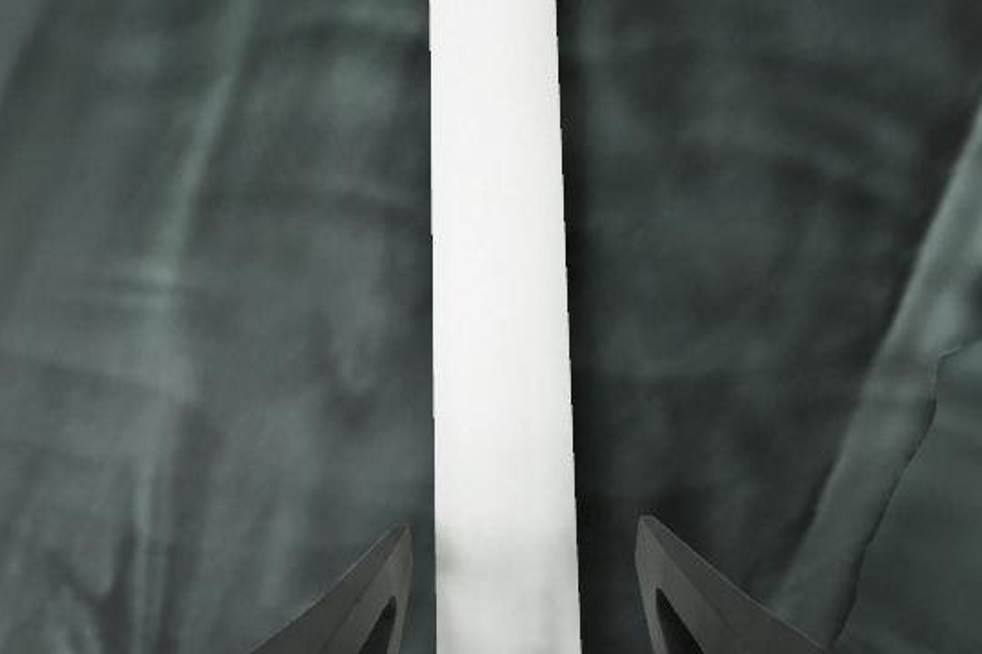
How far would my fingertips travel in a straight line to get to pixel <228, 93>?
about 14.3 centimetres
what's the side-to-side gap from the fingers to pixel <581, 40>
1.7 centimetres right
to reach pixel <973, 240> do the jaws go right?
yep
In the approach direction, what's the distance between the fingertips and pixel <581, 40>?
about 5.8 centimetres
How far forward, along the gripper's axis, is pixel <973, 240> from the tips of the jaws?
about 4.4 centimetres
